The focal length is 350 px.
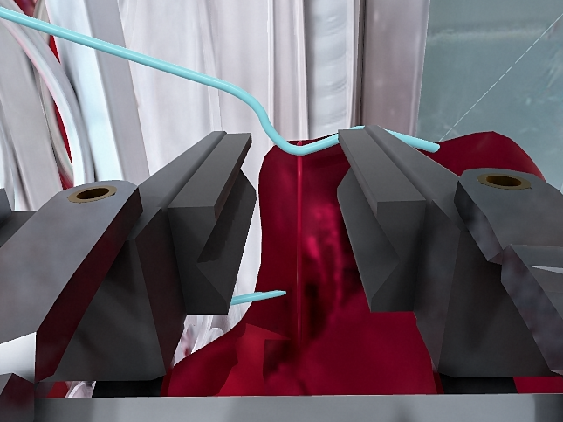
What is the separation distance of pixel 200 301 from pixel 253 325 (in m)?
0.08

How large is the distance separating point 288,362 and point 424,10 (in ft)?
1.41

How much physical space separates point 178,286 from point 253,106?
0.07 meters

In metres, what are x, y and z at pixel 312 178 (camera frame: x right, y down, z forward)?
(0.011, -0.012, 0.126)

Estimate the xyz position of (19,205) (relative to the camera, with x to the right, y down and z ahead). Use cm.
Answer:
(-18.0, -0.4, 24.6)

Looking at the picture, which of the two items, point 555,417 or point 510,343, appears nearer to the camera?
point 555,417

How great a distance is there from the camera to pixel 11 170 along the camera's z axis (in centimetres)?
23.4

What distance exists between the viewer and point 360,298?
116 millimetres

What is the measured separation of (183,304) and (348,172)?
0.210 feet

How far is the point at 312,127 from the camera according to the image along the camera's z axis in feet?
1.29

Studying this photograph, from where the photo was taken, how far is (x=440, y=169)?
64mm

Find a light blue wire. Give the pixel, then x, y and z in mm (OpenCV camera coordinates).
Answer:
(270, 131), at (-4, -26, 114)

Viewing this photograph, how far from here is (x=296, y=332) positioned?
0.430 feet

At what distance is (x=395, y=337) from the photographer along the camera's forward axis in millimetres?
115

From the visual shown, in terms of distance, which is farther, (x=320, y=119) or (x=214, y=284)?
(x=320, y=119)

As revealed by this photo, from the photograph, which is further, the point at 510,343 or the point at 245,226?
the point at 245,226

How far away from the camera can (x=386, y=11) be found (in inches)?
16.25

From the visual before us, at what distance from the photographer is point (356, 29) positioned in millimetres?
379
